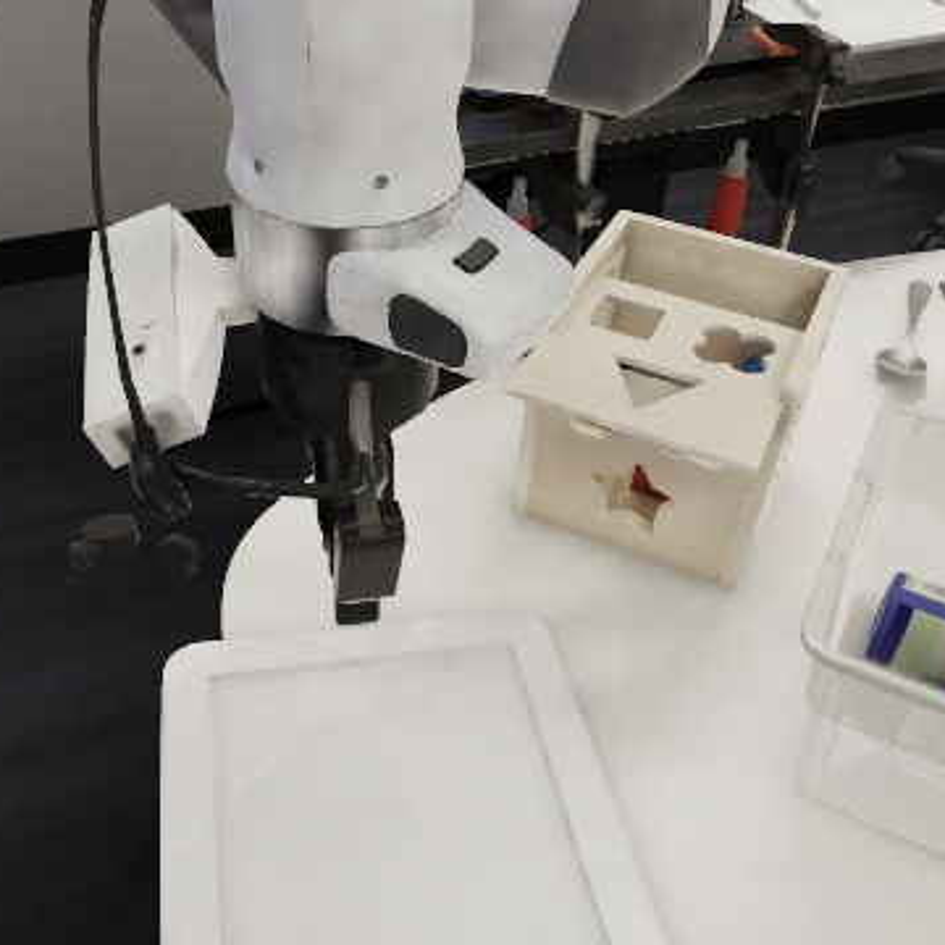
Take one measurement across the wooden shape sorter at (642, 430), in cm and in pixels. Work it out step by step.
Actual size: about 19.5 cm
Edges: (603, 542), (713, 233)
Apparent size = sqrt((713 - 603)^2 + (542 - 233)^2) = 328 px
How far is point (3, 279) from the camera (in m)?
2.240
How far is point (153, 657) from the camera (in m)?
1.546
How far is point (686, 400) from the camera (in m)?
0.559
